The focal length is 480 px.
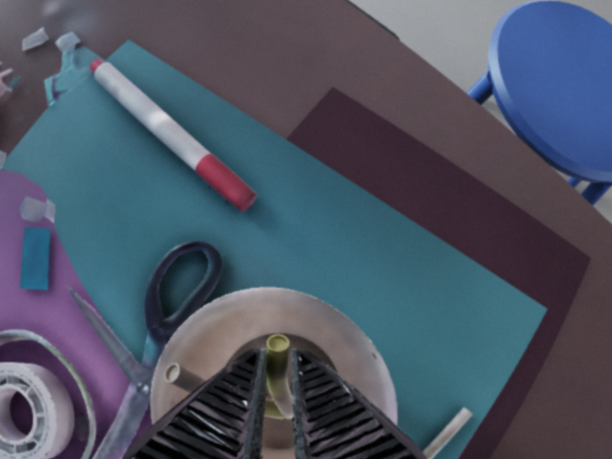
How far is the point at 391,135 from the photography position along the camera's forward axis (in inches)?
10.05

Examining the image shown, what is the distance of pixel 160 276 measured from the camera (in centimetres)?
22.6

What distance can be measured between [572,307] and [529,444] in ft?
0.251

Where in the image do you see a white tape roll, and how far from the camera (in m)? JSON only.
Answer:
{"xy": [48, 417], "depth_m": 0.190}

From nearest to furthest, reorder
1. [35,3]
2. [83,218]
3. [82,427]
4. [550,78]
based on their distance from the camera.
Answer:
[82,427]
[83,218]
[35,3]
[550,78]

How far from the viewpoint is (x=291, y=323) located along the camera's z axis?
7.63 inches

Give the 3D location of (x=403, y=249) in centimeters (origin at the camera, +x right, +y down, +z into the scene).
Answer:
(4.9, 1.0, 23.8)

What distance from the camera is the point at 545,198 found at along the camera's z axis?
0.816ft

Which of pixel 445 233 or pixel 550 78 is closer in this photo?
pixel 445 233

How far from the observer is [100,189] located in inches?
9.50

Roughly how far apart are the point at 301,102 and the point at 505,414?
0.657ft

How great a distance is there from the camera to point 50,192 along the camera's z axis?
9.44 inches

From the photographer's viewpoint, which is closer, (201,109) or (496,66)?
(201,109)

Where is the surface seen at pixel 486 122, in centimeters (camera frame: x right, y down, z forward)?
(10.6, -6.0, 26.0)

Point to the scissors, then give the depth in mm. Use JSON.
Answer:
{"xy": [132, 411], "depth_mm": 208}

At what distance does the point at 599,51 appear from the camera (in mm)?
629

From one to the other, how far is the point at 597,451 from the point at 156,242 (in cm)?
26.2

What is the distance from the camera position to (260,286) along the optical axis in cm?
23.1

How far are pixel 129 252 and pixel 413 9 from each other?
1189mm
